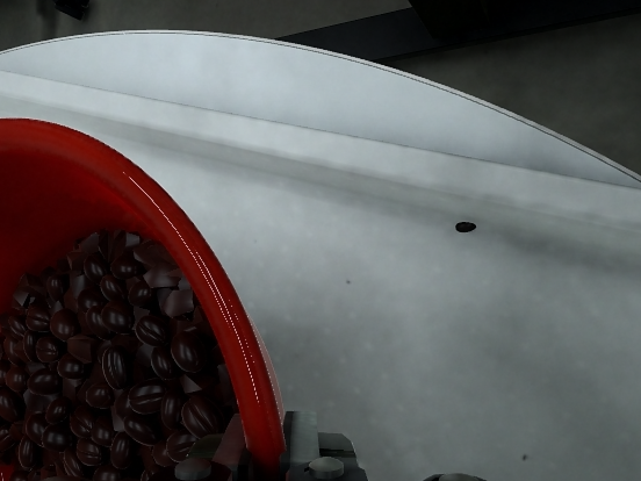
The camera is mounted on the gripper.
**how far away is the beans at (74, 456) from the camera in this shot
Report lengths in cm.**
16.7 cm

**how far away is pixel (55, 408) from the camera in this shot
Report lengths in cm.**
17.1 cm

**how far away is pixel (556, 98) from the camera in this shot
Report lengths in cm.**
88.2 cm

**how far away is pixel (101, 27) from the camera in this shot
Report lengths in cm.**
124.0 cm

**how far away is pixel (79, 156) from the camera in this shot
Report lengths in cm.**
12.4 cm

